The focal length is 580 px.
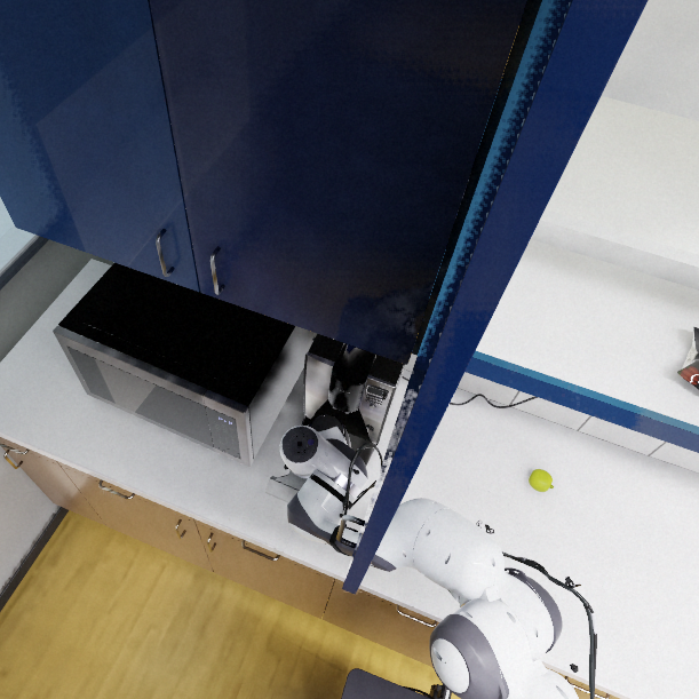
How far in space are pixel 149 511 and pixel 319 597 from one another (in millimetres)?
588

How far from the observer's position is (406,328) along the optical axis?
100.3cm

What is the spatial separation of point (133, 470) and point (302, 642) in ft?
3.377

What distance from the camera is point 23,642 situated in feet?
6.609

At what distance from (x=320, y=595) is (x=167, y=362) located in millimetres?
925

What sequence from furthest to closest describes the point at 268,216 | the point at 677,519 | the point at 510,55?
the point at 677,519 → the point at 268,216 → the point at 510,55

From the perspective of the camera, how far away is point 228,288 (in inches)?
43.03

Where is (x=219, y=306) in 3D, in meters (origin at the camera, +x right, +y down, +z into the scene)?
(-0.325, -0.109, 1.417)

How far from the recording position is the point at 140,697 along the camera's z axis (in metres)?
1.966

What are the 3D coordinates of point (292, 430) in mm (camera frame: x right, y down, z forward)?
(-109, 153, 1093)

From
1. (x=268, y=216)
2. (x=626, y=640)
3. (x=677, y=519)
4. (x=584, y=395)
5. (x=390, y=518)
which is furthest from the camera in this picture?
(x=677, y=519)

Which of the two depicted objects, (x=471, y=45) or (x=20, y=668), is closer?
(x=471, y=45)

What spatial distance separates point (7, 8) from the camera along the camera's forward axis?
75.2 cm

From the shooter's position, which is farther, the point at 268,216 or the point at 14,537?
the point at 14,537

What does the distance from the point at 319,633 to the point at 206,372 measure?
1293 mm

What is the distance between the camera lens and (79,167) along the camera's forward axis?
3.157 feet

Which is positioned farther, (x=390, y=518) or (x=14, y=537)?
(x=14, y=537)

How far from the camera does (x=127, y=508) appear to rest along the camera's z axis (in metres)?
1.813

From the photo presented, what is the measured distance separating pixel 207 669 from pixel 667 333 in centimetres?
183.1

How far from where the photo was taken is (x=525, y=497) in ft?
5.171

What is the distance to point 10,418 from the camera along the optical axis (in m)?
1.548

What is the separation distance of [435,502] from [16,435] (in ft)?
3.866

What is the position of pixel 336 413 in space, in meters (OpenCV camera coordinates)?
(-0.037, 0.180, 1.644)
